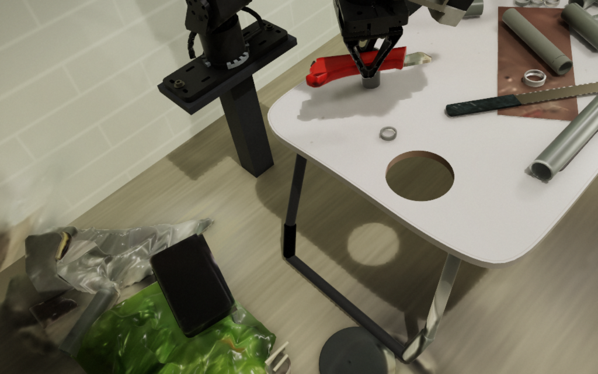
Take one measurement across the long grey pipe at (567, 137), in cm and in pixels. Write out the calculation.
Real span ~ 2.7 cm
Opposite edges: (561, 131), (579, 148)
Apparent span = sqrt((579 - 561)**2 + (148 - 131)**2) = 25 px
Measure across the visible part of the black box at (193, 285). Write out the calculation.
Real span ~ 8.6 cm
Opposite edges: (166, 298), (221, 272)
Apparent span = sqrt((221 - 166)**2 + (298 - 272)**2) = 61 px
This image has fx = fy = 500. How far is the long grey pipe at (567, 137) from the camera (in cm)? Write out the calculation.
Depth = focal length * real span / apparent span = 500 * 2.7 / 25 = 54.0 cm
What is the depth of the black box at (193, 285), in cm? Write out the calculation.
Depth = focal length * real span / apparent span = 500 * 8.6 / 61 = 70.5 cm
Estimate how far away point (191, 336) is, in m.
0.69
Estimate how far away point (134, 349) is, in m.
0.70
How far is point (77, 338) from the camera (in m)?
0.72
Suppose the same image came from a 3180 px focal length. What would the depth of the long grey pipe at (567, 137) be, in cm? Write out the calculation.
Depth = focal length * real span / apparent span = 3180 * 2.7 / 25 = 343.4 cm
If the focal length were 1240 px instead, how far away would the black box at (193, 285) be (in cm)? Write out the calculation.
Depth = focal length * real span / apparent span = 1240 * 8.6 / 61 = 174.8 cm
